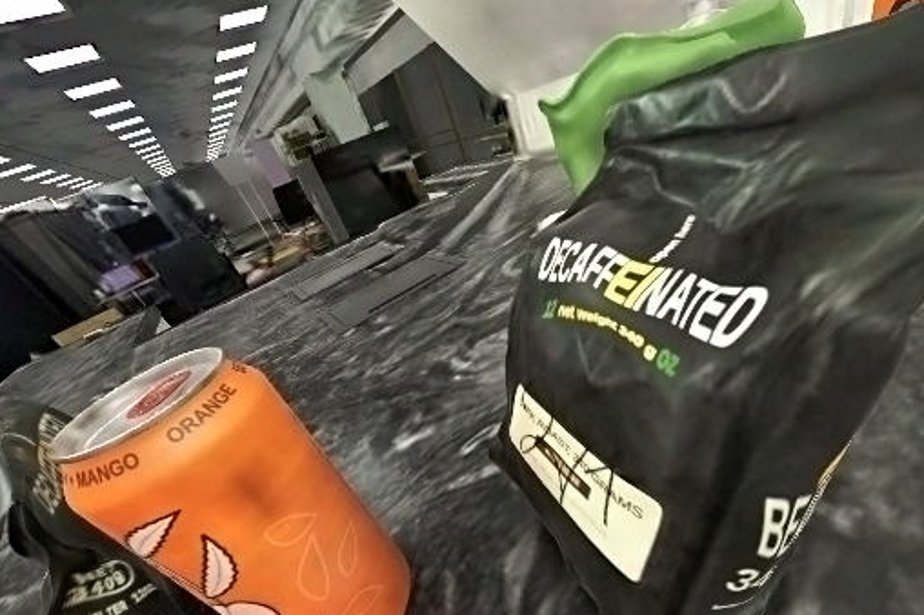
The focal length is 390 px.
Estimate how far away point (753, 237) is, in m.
0.12
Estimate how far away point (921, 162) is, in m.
0.10
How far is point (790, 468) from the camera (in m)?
0.11
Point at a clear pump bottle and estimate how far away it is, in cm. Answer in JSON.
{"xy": [703, 8], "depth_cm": 53.2}
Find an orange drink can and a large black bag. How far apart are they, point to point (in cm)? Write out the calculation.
Orange drink can: at (142, 479), depth ≈ 11.2 cm
Large black bag: at (712, 444), depth ≈ 10.3 cm
Gap across the image ≈ 15.8 cm
Depth gap = 11.2 - 10.3 = 0.9 cm
Total distance = sqrt(gap across the image^2 + depth gap^2) = sqrt(15.8^2 + 0.9^2) = 15.8 cm
